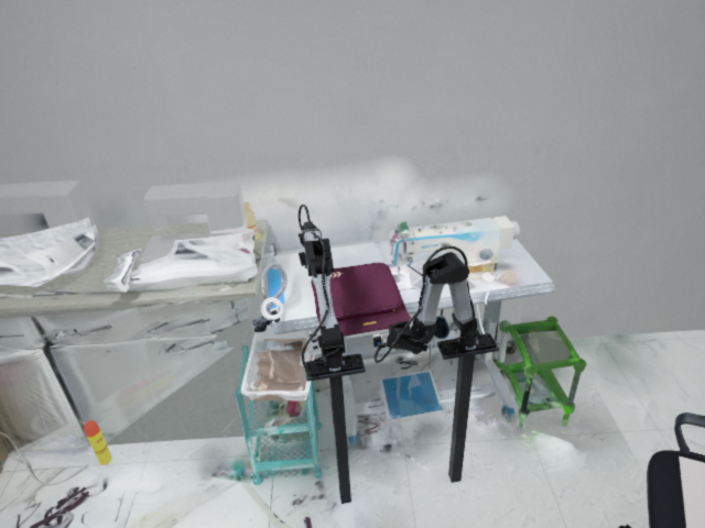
**what depth is the teal plastic rack at x=258, y=463 at
In meters, please. Roughly is fine.**
Close to 2.4m.

**Quick check: how far is the yellow cylinder at x=98, y=448 from point x=454, y=285 (meters)? Roughly is fine.**
It comes to 1.9m.

**Checking: how far is the office chair at x=665, y=468 from my camera right now (meters)? Roughly is fine.**
Roughly 1.9m.

**If I drew a straight line from the office chair at x=665, y=468 to the blue rectangular slab at x=409, y=399, how long would it be (meters)? Roughly is fine.**
Best guess: 1.2m.

**Can you tell how far the blue rectangular slab at x=409, y=399 is from the camera (meters)? Roughly is fine.**
Somewhere near 2.7m.

**distance from camera to point x=518, y=427 (meters)? Roughly is fine.**
That's 2.6m.

**What's the length of the vector from point x=427, y=331 to the teal plastic rack at x=258, y=463 (meters)? Roughly is fine.**
Around 1.1m.

**Which is at less depth: point x=427, y=331 or point x=544, y=375?**
I'd say point x=427, y=331.

